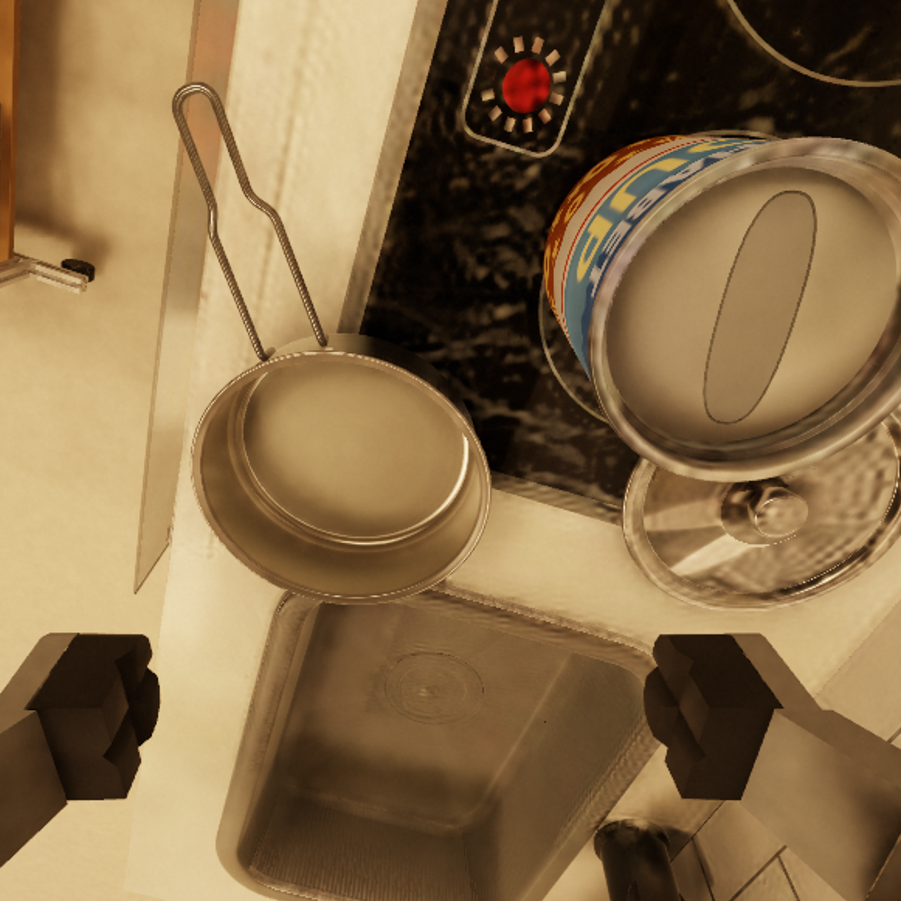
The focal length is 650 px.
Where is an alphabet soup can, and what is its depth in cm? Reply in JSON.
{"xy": [802, 269], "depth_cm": 12.9}
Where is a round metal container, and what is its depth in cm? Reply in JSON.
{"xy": [303, 493], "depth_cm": 24.4}
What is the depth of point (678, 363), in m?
0.140
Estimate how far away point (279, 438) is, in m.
0.232
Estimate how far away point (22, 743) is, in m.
0.083
